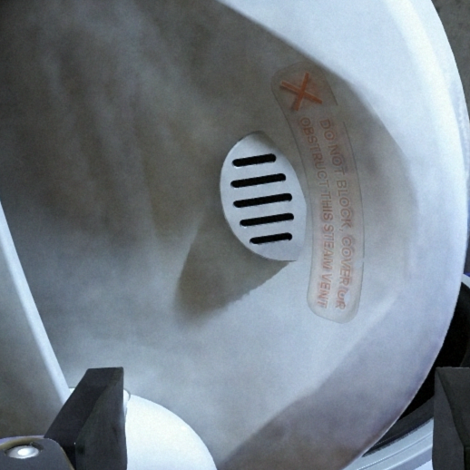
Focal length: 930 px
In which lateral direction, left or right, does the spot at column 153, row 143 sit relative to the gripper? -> Measured against the claw, the spot at column 153, row 143 lies left.
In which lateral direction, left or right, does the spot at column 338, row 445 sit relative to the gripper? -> Measured against the claw, the spot at column 338, row 445 lies right.
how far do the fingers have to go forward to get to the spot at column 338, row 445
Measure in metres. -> The forward offset of the spot at column 338, row 445 from the gripper's fingertips along the gripper's axis is 0.09m.
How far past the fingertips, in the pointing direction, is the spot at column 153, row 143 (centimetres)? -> The spot at column 153, row 143 lies ahead of the gripper tips, along the gripper axis, by 8cm.
